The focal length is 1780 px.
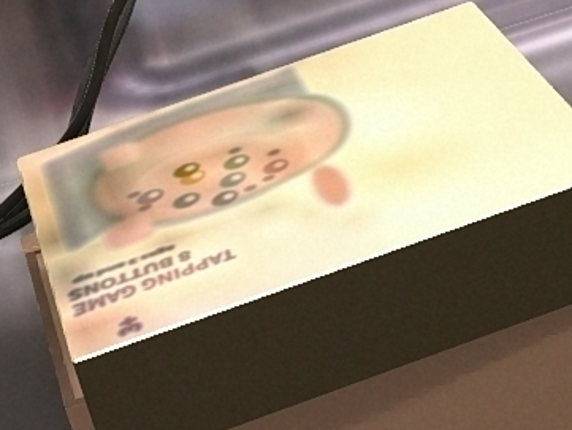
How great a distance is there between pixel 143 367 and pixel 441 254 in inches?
5.37

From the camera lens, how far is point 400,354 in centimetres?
78.7

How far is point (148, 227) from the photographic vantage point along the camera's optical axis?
817 mm

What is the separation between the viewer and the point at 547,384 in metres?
0.85

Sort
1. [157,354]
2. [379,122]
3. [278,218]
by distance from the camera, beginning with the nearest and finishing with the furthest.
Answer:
[157,354]
[278,218]
[379,122]

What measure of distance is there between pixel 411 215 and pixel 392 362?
6.6 centimetres

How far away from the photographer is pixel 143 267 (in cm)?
78.8

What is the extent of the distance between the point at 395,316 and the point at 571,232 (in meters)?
0.09

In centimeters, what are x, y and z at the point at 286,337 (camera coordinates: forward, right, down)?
(76.4, 0.0, 5.2)

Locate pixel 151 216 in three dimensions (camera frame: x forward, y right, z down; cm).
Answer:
(82.4, -6.2, 0.1)

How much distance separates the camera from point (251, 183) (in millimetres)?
831

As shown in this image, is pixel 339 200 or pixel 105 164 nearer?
pixel 339 200

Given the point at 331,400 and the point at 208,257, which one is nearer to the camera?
the point at 208,257

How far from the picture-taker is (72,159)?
0.89m

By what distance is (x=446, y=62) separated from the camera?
89.2 cm

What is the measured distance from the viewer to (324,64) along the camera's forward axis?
919 mm

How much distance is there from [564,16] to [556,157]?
9.62 inches
